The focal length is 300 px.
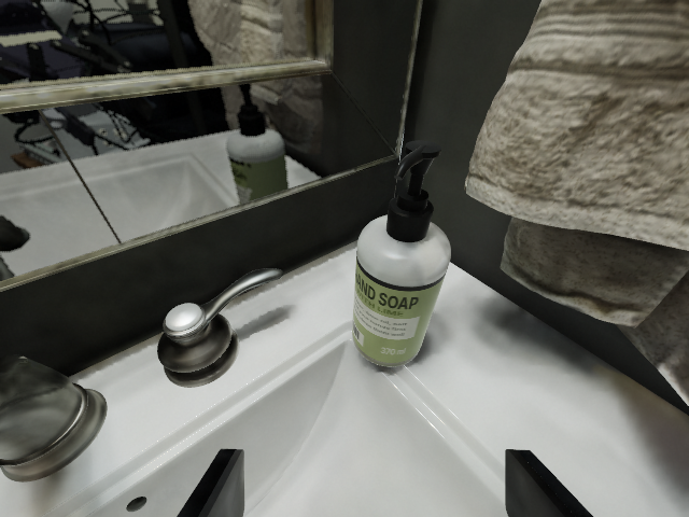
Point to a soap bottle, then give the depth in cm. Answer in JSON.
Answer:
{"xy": [408, 282], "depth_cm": 19.3}

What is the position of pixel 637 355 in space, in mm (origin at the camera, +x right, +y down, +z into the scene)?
(249, 83, 252)

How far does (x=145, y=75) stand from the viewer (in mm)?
179

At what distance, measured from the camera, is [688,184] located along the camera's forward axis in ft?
0.450

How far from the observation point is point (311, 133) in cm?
25.7

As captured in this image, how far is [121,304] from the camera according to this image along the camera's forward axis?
0.824ft

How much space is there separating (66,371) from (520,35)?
0.459m

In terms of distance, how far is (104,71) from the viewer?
0.167 metres

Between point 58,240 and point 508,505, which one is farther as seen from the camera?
point 58,240

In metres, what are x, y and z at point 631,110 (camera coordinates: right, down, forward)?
(0.130, -0.067, 0.135)

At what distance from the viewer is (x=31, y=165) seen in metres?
0.161

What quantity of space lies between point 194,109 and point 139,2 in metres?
0.054

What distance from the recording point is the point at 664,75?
128 mm

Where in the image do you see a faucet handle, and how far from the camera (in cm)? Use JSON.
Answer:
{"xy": [185, 319], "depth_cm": 23.1}

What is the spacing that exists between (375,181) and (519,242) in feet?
0.610

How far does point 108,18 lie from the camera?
0.157 meters

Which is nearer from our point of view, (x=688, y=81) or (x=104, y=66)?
(x=688, y=81)

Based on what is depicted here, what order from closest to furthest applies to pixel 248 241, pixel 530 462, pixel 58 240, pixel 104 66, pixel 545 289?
pixel 530 462
pixel 104 66
pixel 58 240
pixel 545 289
pixel 248 241

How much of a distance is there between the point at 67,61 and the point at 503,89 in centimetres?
23.6
